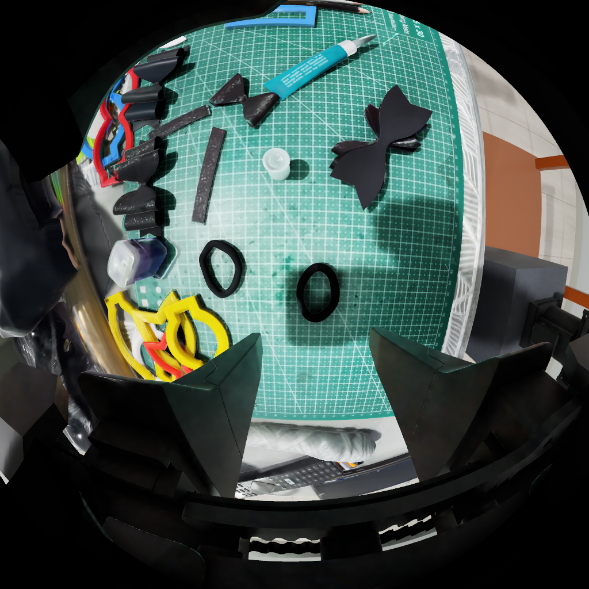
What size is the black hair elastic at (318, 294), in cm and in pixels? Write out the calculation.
Actual span ~ 4.7 cm
Endpoints: (318, 263), (318, 322)
Span in pixels = 322 - 263 = 59 px
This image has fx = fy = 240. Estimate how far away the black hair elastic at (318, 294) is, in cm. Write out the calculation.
Depth = focal length * actual span / span in pixels = 240 * 4.7 / 59 = 19.1 cm
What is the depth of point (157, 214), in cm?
16.7
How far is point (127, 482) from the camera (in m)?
0.030
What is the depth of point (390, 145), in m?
0.135
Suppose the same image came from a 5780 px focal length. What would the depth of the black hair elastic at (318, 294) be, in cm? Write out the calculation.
Depth = focal length * actual span / span in pixels = 5780 * 4.7 / 59 = 460.4 cm
